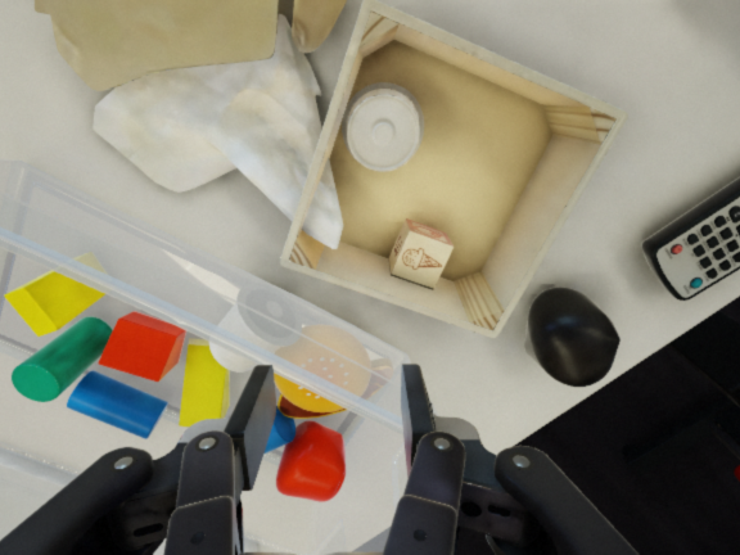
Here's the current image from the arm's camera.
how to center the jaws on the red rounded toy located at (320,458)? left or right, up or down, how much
1.0 in left / 5.3 in down
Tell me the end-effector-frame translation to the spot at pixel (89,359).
7.0 in left / 2.2 in down / 4.4 in forward
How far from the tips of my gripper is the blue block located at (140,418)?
8.9 in
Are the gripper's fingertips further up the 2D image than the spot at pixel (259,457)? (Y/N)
Y
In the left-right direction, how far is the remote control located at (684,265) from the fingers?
8.4 in right
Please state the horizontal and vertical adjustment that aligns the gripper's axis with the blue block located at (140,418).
6.2 in left / 4.3 in down
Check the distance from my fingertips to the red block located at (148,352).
7.3 in
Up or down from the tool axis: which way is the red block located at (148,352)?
down
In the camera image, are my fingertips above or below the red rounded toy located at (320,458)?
above
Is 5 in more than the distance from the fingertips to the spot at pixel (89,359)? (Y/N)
N
